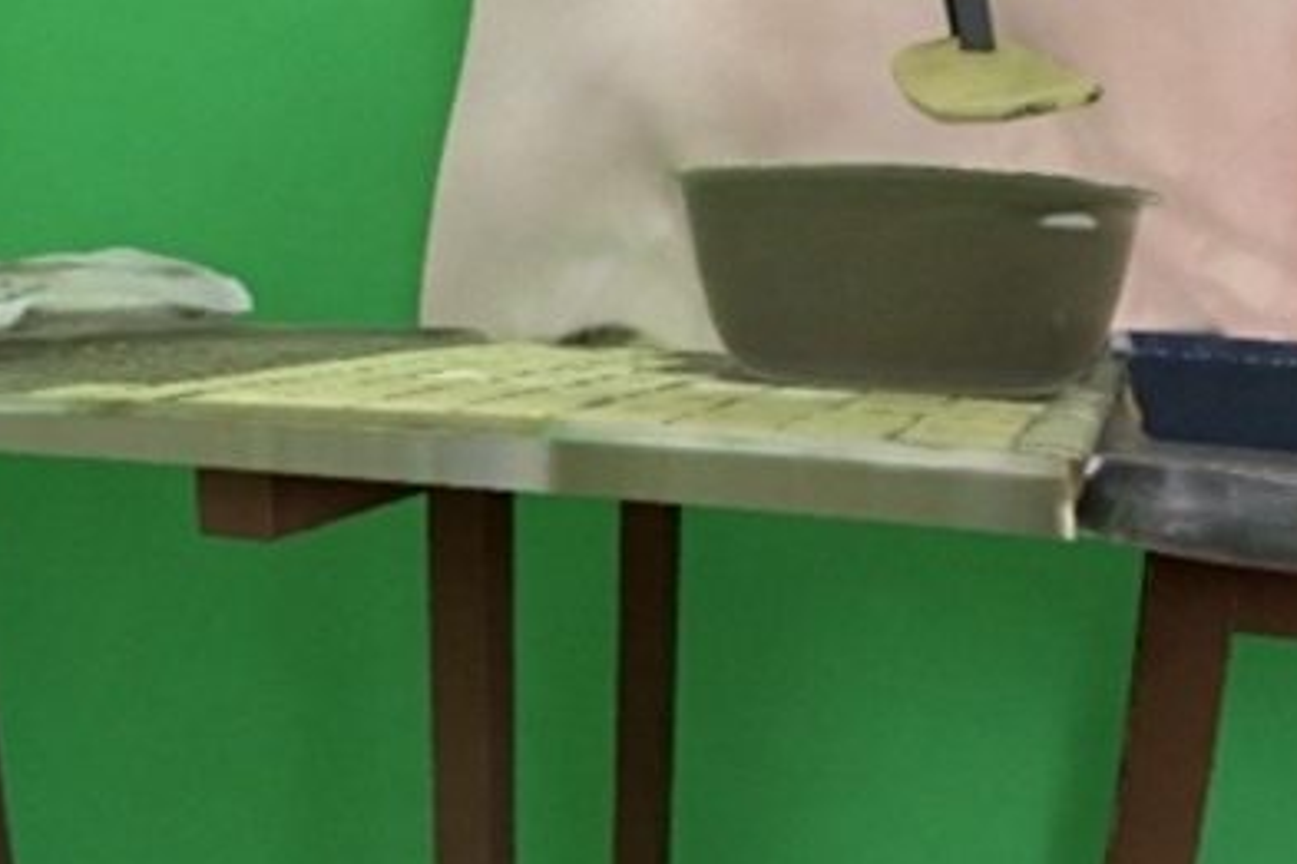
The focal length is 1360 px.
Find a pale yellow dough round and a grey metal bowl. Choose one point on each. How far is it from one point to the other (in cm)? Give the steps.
Pale yellow dough round: pixel (971, 91), depth ≈ 69.7 cm
Grey metal bowl: pixel (971, 326), depth ≈ 65.0 cm
Offset across the image ≈ 14.6 cm
Depth offset = 69.7 - 65.0 = 4.7 cm
Total distance = √(offset across the image² + depth offset²) = √(14.6² + 4.7²) = 15.3 cm
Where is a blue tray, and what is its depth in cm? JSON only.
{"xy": [1292, 395], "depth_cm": 60.9}
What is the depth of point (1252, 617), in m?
0.60
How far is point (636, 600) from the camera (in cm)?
107.6
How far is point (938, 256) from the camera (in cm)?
63.6
